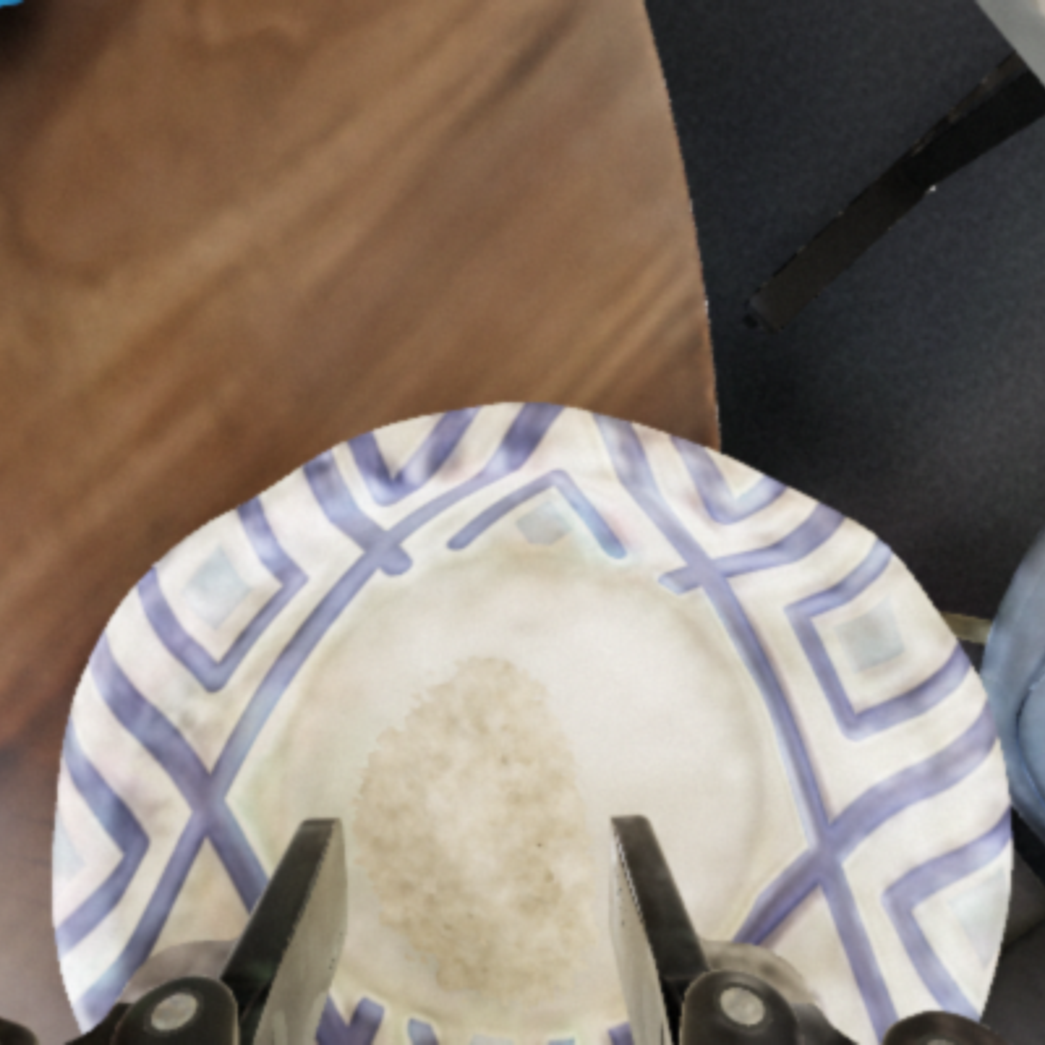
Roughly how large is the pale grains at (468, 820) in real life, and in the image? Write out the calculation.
Actual size ~ 6.9 cm
Edges: (441, 685), (505, 1005)
Size in the image = sqrt((505 - 441)**2 + (1005 - 685)**2) = 326 px
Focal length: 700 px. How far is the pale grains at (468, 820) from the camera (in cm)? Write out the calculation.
Depth = focal length * actual size / size in the image = 700 * 6.9 / 326 = 14.8 cm
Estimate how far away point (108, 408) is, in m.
0.137
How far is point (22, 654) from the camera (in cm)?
14.1
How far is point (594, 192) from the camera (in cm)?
13.5
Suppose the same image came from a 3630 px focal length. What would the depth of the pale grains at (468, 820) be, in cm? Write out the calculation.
Depth = focal length * actual size / size in the image = 3630 * 6.9 / 326 = 76.8 cm
